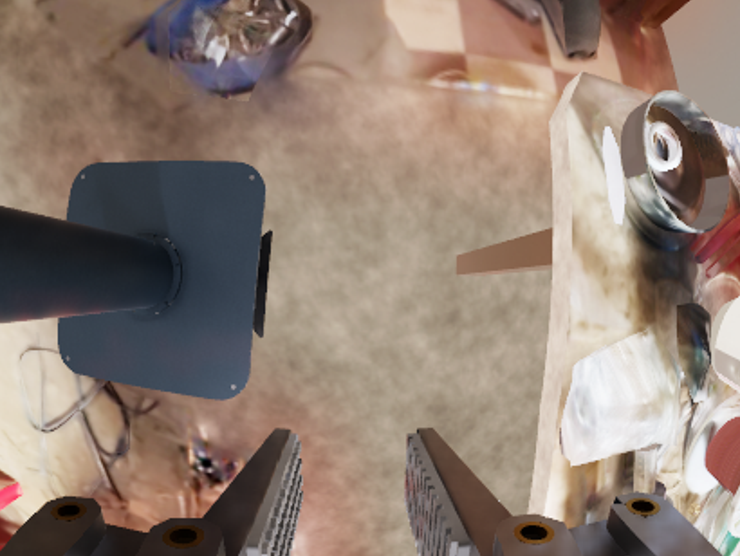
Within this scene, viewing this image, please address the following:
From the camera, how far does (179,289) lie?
0.824 meters

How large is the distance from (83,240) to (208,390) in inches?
17.86

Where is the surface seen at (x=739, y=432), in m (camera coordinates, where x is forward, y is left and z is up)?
(0.278, -0.388, -0.152)

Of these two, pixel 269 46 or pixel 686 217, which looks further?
pixel 269 46

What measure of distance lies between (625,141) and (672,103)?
8.6 centimetres

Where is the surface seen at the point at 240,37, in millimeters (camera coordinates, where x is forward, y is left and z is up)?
(1019, 371, 719)

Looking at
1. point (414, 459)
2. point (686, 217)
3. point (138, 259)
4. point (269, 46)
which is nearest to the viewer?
point (414, 459)

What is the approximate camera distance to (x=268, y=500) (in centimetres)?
6.5

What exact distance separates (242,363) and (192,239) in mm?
294

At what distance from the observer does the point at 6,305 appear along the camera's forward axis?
33.7 cm

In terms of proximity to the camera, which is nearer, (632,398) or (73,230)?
(632,398)

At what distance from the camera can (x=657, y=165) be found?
0.291m

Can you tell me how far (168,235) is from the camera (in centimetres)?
82.6

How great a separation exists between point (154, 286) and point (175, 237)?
0.145 m

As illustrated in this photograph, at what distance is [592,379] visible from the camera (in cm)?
26.4

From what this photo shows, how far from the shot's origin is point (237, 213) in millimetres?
835

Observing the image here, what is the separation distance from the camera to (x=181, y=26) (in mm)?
918

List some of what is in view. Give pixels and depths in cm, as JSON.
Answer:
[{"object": "crumpled plastic bag", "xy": [618, 374], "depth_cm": 27.2}, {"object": "white strip", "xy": [610, 157], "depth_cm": 31.5}, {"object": "cream tub", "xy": [737, 342], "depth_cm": 27.4}]
